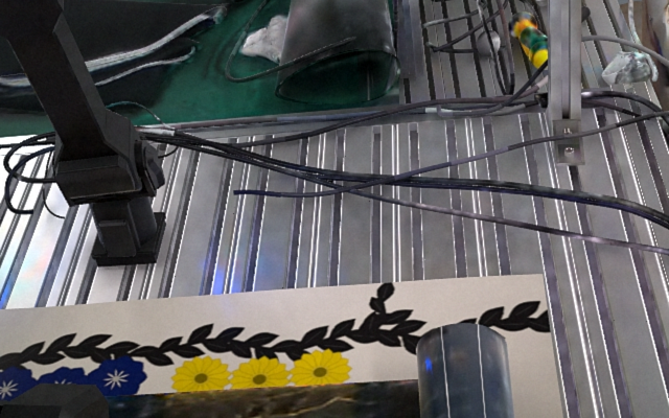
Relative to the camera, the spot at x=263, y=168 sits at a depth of 126 centimetres.
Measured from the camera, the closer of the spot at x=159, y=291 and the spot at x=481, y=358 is the spot at x=481, y=358.
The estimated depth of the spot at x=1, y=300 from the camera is 114 centimetres.
